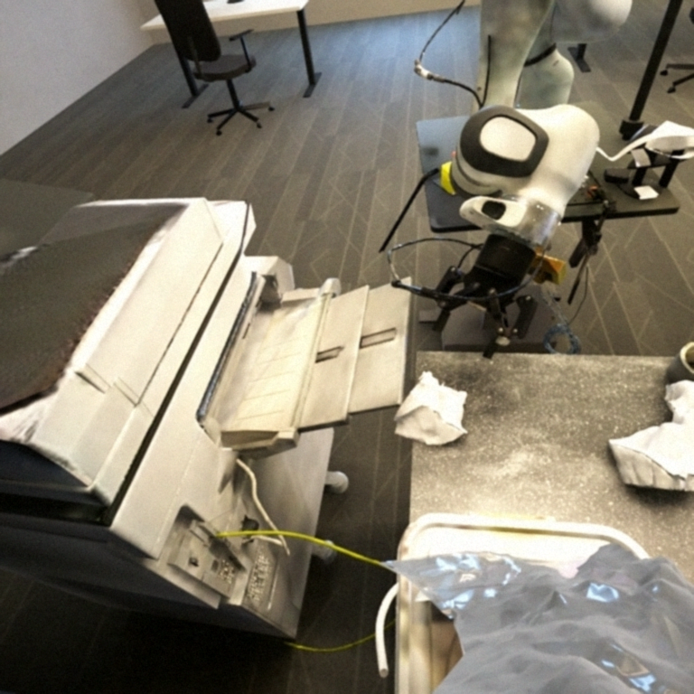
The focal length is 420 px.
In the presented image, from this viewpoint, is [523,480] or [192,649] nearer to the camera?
[523,480]

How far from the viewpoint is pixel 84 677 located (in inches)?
49.56

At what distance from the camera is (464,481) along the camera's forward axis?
2.018ft

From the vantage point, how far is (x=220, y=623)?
1.17 m

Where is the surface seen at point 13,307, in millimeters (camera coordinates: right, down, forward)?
(-376, -44, 478)

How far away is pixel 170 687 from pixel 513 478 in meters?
1.24

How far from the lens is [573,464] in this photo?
2.005 feet

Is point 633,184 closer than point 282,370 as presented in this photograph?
No

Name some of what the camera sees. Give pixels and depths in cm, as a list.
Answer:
- white crumpled tissue (422, 422): 65.5 cm

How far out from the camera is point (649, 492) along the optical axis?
0.57m

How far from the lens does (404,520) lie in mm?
1426

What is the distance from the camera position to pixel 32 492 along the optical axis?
47.8 centimetres

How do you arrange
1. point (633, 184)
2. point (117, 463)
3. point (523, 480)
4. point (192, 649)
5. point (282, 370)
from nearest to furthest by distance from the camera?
point (117, 463)
point (523, 480)
point (282, 370)
point (633, 184)
point (192, 649)

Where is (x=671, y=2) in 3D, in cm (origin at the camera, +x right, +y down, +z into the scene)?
(76.8, -81.5, 100.2)

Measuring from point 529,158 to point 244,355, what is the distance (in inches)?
25.84

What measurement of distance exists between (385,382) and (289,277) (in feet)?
1.51

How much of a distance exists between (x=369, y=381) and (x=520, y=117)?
42.9cm

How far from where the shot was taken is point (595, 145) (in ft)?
1.84
